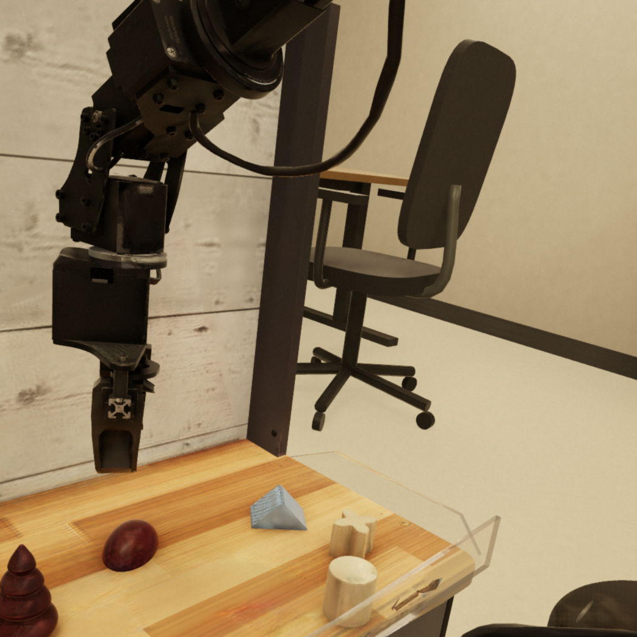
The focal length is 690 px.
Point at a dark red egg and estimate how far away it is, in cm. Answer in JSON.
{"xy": [132, 547], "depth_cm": 42.2}
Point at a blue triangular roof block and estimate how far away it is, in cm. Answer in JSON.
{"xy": [267, 512], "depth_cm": 48.4}
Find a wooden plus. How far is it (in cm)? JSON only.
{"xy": [347, 539], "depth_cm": 46.0}
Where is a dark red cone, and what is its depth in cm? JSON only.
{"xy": [25, 595], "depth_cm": 34.0}
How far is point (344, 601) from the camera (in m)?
0.39
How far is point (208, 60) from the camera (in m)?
0.27
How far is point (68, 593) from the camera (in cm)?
39.2
